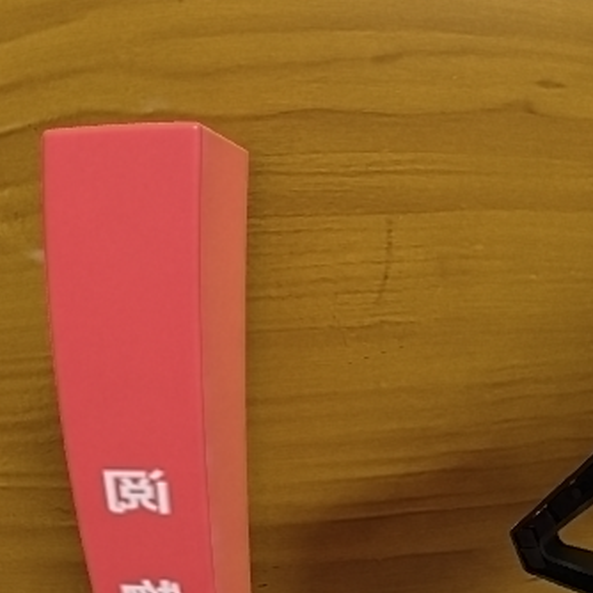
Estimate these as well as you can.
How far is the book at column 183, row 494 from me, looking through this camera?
It's roughly 3.8 inches from the lens.
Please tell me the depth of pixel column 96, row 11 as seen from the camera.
I'd estimate 8.7 inches.
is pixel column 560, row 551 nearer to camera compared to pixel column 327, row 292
yes
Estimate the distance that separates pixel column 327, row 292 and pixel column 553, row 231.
They're about 4.2 inches apart.
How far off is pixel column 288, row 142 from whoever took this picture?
The camera is 9.4 inches from pixel column 288, row 142.
